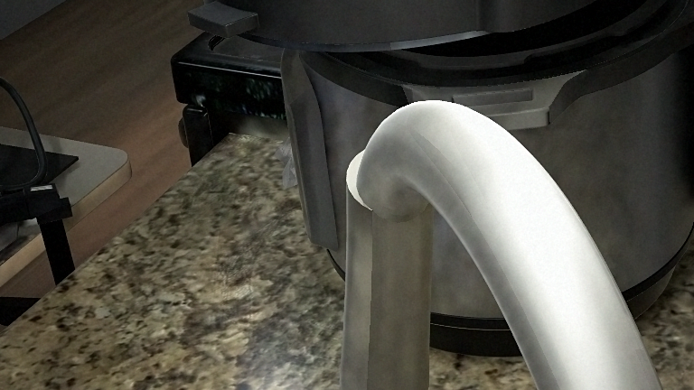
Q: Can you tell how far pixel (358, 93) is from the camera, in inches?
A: approximately 29.2 inches
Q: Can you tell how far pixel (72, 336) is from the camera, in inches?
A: approximately 34.9 inches
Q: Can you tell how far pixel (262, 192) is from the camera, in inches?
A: approximately 40.4 inches
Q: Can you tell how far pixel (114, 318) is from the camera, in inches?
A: approximately 35.5 inches
